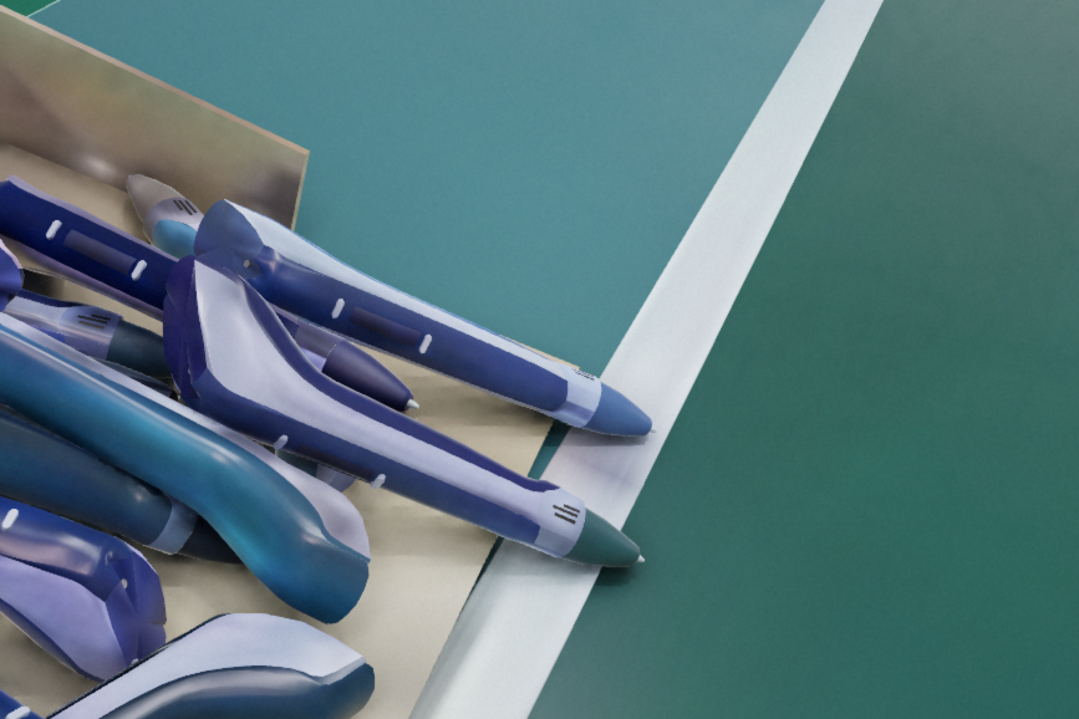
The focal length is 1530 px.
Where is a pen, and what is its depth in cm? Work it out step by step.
Position in the image: (589, 406)
Edges: (199, 227), (631, 436)
Apparent size = sqrt((631 - 199)^2 + (436 - 227)^2) = 480 px
Actual size: about 17.9 cm
Distance from the camera = focal length * actual size / apparent size = 1530 * 17.9 / 480 = 57.1 cm
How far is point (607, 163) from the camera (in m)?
0.772
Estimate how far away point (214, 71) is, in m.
0.724
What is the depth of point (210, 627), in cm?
43.6
